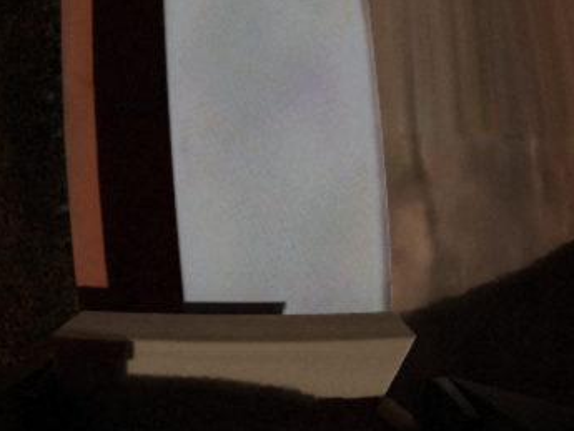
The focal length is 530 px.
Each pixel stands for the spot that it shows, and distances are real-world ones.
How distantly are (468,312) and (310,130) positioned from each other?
4.18 inches

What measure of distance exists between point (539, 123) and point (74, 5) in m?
0.19

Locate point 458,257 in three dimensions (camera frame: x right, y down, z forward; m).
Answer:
(0.065, 0.016, 0.194)

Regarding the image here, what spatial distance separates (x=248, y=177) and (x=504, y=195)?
4.35 inches

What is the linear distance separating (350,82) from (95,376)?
9.4 centimetres

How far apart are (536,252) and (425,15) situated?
0.334 ft

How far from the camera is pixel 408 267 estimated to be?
193 millimetres

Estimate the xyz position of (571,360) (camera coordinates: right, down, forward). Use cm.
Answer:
(12.1, 6.3, 20.0)

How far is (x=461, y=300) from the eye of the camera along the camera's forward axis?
19.5cm

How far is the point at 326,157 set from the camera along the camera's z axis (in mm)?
136

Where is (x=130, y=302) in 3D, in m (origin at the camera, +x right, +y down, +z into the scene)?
(-0.057, 0.032, 0.189)

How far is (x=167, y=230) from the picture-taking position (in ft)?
0.62

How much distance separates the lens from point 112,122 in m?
0.18

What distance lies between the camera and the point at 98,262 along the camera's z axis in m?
0.19

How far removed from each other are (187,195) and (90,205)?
2.73 inches

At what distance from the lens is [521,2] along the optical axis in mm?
189

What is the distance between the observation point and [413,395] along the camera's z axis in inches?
7.75

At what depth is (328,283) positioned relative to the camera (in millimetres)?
138
